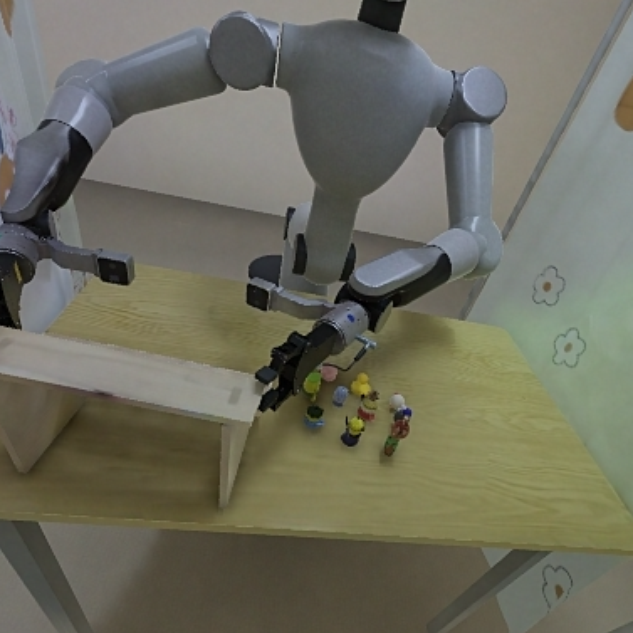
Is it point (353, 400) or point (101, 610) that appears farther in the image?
point (101, 610)

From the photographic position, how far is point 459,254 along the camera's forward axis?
700 mm

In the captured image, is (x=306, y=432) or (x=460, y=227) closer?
(x=306, y=432)

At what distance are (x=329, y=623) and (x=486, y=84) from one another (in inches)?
53.16

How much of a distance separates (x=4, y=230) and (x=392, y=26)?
69.4 centimetres

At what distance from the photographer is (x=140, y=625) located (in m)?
0.906

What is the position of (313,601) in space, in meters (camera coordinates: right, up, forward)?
(-0.006, -0.824, 1.009)

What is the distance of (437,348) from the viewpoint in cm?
87.4

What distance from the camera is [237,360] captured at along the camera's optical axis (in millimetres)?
707

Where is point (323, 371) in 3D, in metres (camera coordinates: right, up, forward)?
(0.016, -0.107, 0.690)

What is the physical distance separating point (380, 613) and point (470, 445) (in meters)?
0.743

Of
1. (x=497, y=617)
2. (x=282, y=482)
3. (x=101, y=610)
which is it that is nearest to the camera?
(x=282, y=482)

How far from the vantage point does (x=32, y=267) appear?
0.536m

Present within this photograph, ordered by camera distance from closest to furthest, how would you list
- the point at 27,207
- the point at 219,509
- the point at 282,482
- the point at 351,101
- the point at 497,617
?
1. the point at 219,509
2. the point at 282,482
3. the point at 27,207
4. the point at 351,101
5. the point at 497,617

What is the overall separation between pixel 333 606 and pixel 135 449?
34.22 inches

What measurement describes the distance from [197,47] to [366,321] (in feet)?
1.859

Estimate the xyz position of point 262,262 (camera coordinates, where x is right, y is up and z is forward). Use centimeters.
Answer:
(-22.1, 21.4, 167.6)

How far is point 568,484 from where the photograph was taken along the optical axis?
1.987 ft

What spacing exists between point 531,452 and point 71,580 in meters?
1.171

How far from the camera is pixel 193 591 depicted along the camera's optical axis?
0.985 metres

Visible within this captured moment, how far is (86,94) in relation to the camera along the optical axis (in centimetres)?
71.4

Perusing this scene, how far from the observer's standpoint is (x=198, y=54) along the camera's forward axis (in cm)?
72.6

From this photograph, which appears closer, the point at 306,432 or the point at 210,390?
the point at 210,390
